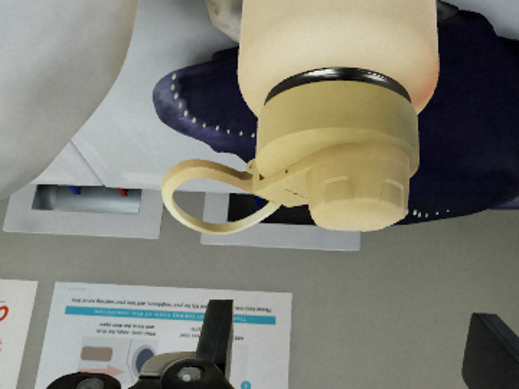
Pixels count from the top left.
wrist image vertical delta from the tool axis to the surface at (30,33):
Up: 87 mm
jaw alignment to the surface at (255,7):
Left: 26 mm and up: 97 mm
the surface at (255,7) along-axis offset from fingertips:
104 mm
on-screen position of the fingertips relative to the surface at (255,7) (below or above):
Below
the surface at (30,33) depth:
251 mm
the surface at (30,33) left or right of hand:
Left
